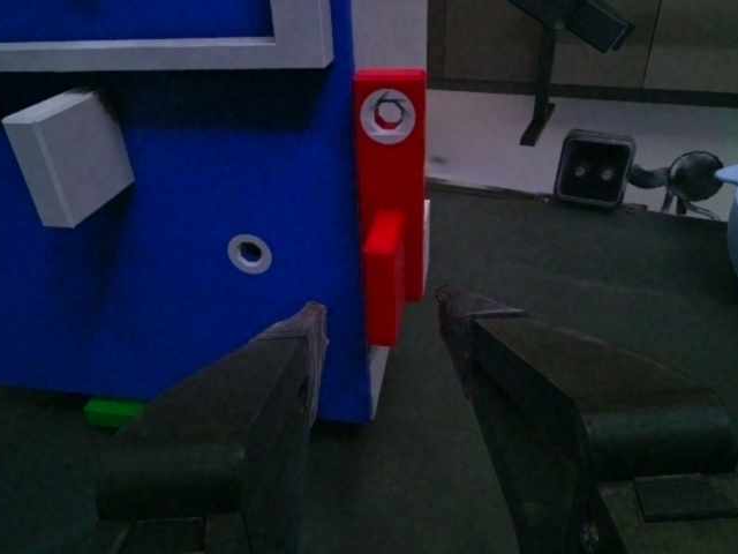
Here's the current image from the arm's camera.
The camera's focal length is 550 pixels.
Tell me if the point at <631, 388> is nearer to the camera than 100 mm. Yes
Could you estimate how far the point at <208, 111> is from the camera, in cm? 15.7 cm.
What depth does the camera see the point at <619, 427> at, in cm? 7.4 cm or so.
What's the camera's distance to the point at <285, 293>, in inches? That's 7.4 in.
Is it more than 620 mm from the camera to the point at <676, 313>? No
